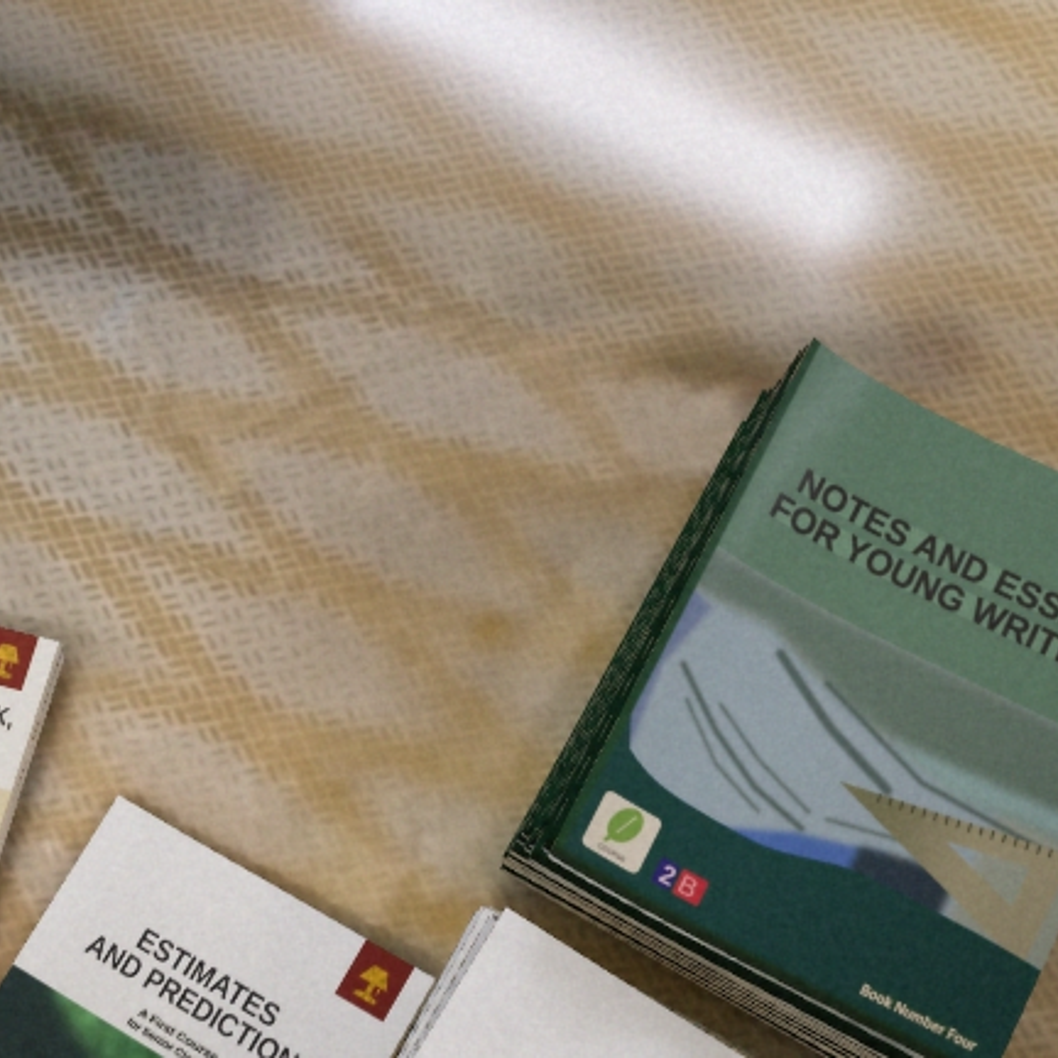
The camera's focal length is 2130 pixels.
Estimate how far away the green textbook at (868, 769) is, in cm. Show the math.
Physical size ≈ 27.1 cm
Endpoints: (764, 977), (1026, 458)
Size in the image = √((1026 − 764)² + (977 − 458)²) = 581 px
Depth = focal length × physical size / size in the image = 2130 × 27.1 / 581 = 99.4 cm
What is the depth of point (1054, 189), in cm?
127.3
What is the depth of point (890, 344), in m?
1.256
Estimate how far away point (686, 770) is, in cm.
95.6
